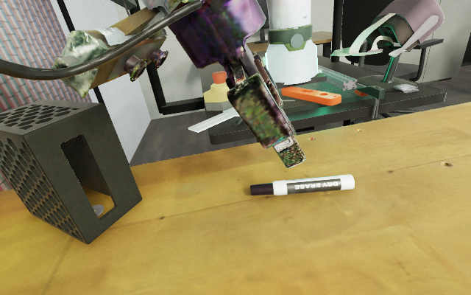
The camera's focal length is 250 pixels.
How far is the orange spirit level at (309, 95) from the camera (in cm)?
68.0
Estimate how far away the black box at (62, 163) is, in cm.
30.2
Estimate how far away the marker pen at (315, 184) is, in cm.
28.4
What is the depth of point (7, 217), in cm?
33.6
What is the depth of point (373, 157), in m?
0.342
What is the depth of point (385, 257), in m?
0.212
